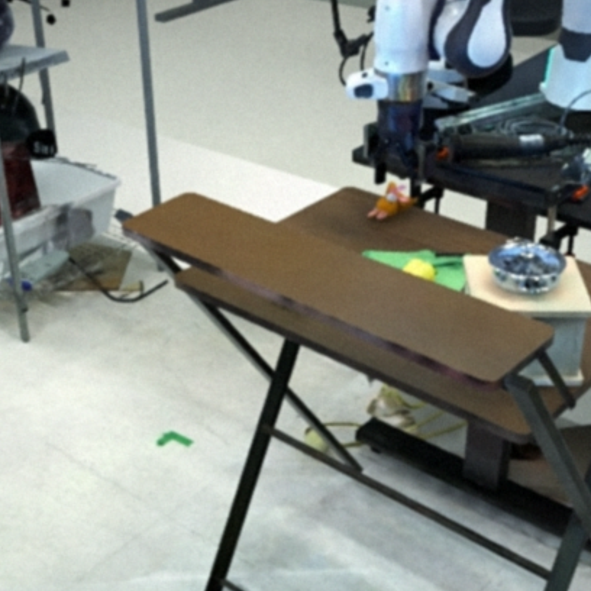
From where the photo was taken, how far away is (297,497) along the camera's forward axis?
2312mm

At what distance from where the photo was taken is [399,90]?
1726 mm

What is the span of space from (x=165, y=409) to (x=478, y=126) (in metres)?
1.041

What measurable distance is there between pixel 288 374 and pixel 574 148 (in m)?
0.660

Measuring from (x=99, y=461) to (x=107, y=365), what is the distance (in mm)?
397

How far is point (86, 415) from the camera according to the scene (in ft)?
8.446

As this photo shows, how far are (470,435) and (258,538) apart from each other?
47.9 cm

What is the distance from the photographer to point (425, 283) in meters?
1.396

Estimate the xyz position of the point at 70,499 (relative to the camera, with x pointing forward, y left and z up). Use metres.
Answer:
(2.305, 0.487, -0.441)

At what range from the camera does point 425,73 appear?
173.3 cm

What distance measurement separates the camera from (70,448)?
2461 millimetres

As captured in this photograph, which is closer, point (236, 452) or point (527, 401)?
point (527, 401)

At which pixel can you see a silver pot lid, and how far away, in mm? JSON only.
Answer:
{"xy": [541, 262], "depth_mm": 1412}

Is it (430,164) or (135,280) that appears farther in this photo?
(135,280)

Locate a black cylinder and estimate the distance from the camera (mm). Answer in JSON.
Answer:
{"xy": [462, 149], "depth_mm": 1908}

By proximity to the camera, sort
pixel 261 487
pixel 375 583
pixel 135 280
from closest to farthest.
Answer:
pixel 375 583, pixel 261 487, pixel 135 280

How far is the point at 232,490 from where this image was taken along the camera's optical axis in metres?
2.332

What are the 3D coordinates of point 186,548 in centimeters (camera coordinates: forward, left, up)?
(217.4, 22.2, -51.2)

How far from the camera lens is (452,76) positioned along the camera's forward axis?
1.970m
